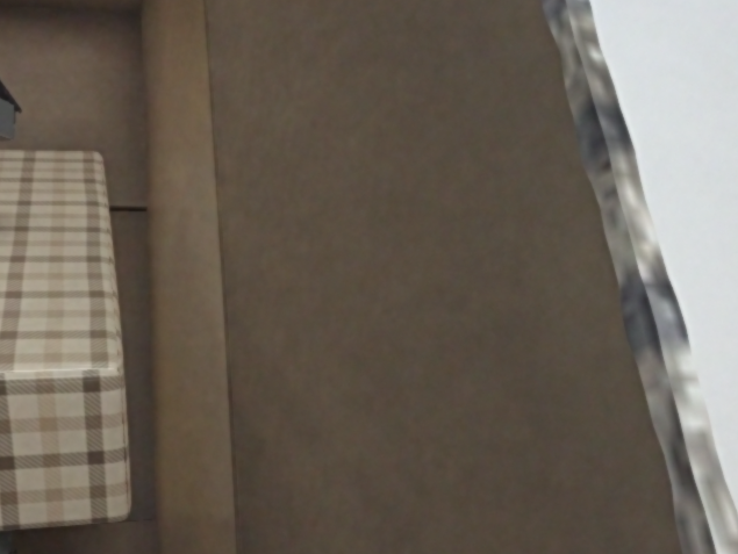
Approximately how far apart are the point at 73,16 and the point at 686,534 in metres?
0.25

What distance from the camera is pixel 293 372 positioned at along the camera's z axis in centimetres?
10.8

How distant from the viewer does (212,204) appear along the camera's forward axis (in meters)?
0.14

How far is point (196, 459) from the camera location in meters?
0.15

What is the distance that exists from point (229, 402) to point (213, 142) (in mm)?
44

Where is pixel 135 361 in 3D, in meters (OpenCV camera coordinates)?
(-0.059, 0.021, 0.222)

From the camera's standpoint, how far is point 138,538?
20.2cm

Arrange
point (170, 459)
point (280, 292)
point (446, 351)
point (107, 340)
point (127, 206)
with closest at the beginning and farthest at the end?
point (446, 351) → point (280, 292) → point (107, 340) → point (170, 459) → point (127, 206)

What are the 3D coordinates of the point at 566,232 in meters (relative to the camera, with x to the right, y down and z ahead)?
(0.016, -0.004, 0.071)

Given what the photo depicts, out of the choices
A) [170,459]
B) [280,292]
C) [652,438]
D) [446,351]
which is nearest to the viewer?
[652,438]

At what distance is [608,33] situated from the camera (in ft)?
1.08

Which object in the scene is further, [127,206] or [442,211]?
[127,206]

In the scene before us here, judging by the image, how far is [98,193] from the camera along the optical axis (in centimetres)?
19.2

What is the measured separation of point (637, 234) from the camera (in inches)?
2.57

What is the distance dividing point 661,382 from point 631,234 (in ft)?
0.04

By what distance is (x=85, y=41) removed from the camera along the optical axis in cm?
25.6

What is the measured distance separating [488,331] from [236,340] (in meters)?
0.06

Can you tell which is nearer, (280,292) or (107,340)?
(280,292)

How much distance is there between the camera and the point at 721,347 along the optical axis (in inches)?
11.04

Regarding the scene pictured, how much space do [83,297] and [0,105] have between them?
3.5 centimetres

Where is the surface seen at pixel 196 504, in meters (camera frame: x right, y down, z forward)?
(-0.029, 0.038, 0.150)

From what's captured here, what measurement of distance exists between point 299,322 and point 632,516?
0.06 metres

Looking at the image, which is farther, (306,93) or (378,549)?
(306,93)
